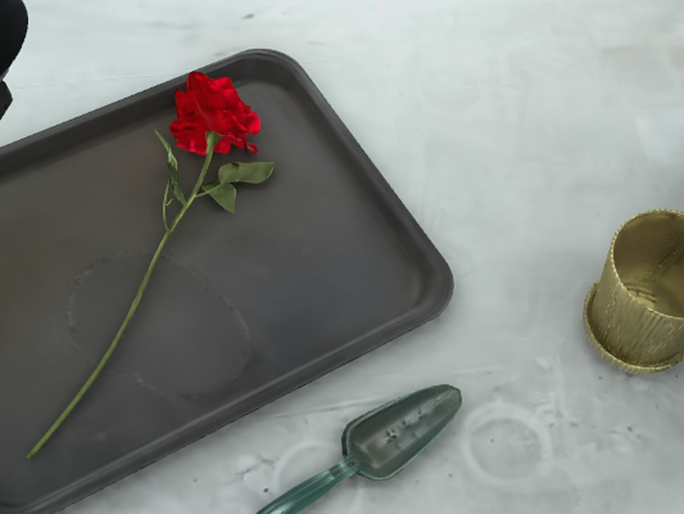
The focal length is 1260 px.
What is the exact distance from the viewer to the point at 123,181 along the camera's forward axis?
1033 millimetres

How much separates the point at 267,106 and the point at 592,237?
0.981 ft

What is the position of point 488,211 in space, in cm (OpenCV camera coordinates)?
(12.3, -3.8, 105.6)

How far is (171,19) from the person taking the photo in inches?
44.70

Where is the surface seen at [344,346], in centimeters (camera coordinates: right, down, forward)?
(0.2, 6.8, 96.1)

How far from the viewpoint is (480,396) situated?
964 millimetres

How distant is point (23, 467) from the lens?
2.942 feet

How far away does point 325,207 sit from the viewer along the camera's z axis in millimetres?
1038

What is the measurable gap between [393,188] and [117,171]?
0.230 meters

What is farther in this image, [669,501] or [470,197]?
[470,197]

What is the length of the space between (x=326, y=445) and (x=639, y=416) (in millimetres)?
244

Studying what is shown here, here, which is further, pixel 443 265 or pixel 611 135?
pixel 611 135

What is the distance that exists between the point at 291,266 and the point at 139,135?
0.179 m

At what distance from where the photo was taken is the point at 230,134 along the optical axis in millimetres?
1047

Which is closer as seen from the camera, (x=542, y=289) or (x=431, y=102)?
(x=542, y=289)

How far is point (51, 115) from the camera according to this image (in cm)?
106.7

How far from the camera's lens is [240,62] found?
3.575ft
